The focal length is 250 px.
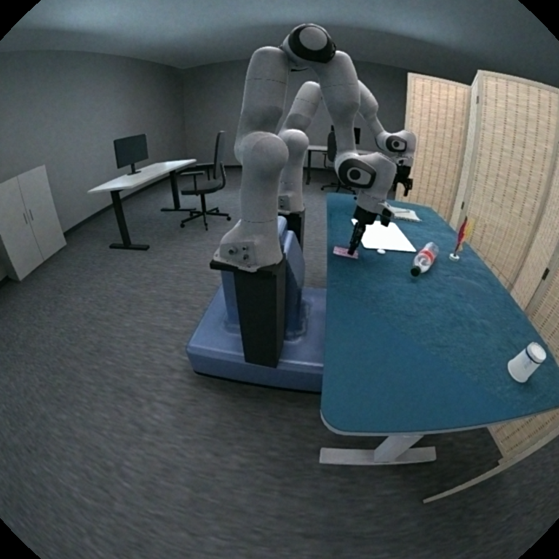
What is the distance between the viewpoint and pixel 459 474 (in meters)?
0.72

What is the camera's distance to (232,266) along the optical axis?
756 millimetres

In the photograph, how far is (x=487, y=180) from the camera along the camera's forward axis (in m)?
1.04

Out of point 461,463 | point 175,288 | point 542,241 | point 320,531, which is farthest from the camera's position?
point 175,288

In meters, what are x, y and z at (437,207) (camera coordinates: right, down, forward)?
(1.294, -0.595, 1.744)

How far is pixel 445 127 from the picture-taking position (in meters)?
1.39

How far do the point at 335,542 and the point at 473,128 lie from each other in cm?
223.1

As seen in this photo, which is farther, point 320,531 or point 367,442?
point 367,442

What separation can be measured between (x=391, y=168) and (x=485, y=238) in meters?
1.07

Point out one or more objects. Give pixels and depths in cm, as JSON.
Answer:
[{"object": "white cup", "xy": [520, 370], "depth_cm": 38.1}, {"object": "clear plastic bottle", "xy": [432, 251], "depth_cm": 78.7}]

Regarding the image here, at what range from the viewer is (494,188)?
1.02 metres

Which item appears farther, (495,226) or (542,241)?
(495,226)

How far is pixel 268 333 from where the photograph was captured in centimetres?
91.0

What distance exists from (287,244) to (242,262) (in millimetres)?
299

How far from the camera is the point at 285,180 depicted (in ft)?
3.56

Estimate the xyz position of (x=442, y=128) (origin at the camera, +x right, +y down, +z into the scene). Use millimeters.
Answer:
(1241, -1147, 1401)

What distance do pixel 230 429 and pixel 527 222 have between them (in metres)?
1.90

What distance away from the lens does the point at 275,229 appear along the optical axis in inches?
28.85
